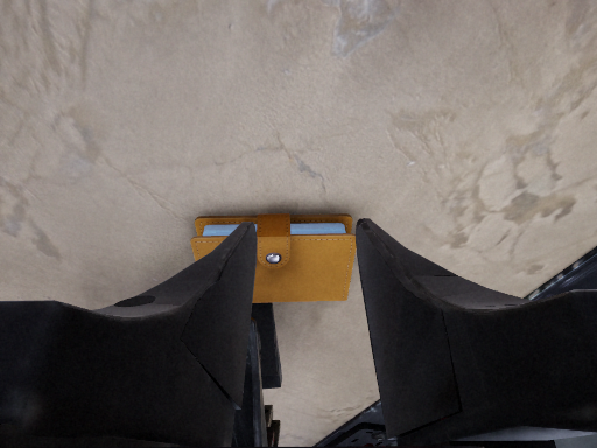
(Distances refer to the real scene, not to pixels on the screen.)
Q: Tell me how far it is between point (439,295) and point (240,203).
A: approx. 17.8 cm
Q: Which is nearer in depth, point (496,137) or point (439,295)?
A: point (439,295)
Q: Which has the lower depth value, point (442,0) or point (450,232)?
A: point (442,0)
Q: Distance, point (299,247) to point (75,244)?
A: approx. 15.7 cm
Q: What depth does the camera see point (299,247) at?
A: approx. 23.5 cm
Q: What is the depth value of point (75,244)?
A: approx. 25.5 cm
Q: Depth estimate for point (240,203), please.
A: approx. 23.6 cm
